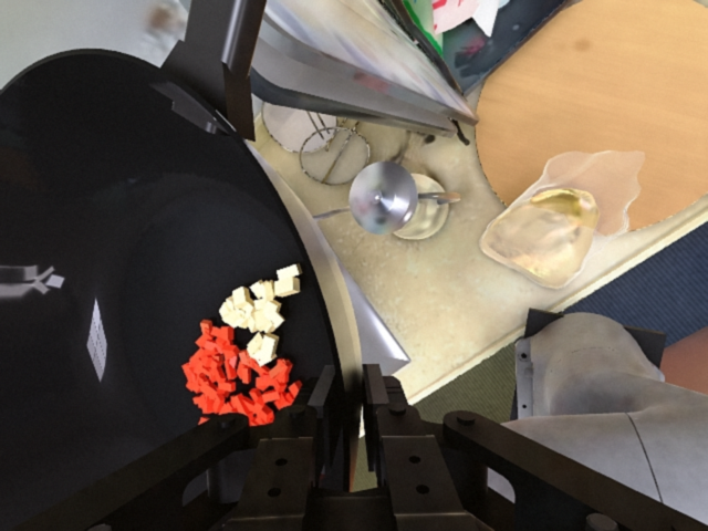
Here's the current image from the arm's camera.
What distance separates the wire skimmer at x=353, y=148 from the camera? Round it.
70 centimetres
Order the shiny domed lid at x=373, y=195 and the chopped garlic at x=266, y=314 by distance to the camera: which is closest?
the chopped garlic
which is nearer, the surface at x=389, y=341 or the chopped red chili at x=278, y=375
the chopped red chili at x=278, y=375
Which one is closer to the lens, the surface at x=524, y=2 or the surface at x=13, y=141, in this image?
the surface at x=13, y=141
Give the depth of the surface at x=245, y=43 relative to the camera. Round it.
14 centimetres
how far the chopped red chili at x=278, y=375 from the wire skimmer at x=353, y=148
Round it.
56 centimetres
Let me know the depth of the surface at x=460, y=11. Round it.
51 centimetres
